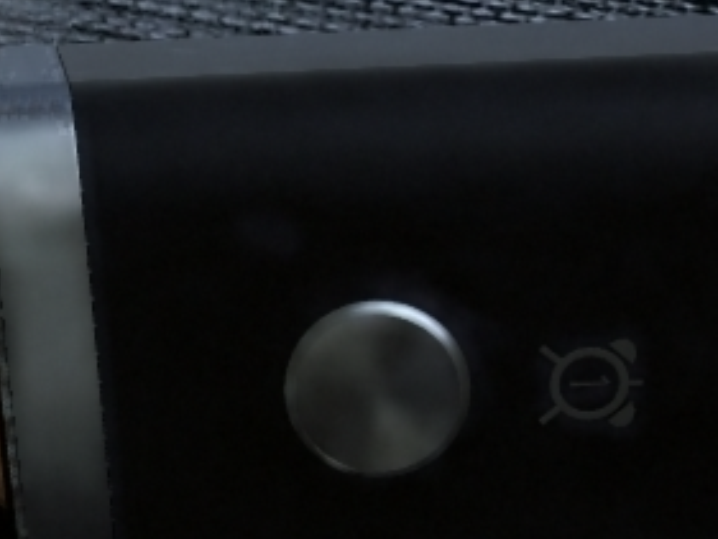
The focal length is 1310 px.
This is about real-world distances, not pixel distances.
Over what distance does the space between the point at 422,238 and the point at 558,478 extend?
1.6 cm

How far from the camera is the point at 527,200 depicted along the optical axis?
7.0 cm

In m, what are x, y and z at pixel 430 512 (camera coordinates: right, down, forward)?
(0.004, 0.014, 0.074)

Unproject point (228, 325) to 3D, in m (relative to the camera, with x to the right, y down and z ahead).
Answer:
(-0.007, 0.003, 0.072)

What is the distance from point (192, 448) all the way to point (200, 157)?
0.053 feet

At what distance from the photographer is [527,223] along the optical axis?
70 mm

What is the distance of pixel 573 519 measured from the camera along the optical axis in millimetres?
74

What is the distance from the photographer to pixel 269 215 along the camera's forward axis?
7.0cm

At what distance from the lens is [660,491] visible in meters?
0.074

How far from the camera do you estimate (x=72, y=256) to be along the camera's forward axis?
0.071 metres

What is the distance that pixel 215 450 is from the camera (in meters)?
0.073

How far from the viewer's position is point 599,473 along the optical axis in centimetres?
7.3

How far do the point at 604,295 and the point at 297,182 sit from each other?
0.057ft

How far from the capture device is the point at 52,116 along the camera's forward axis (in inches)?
2.86

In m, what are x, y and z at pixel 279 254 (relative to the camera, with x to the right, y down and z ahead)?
(-0.004, -0.001, 0.071)
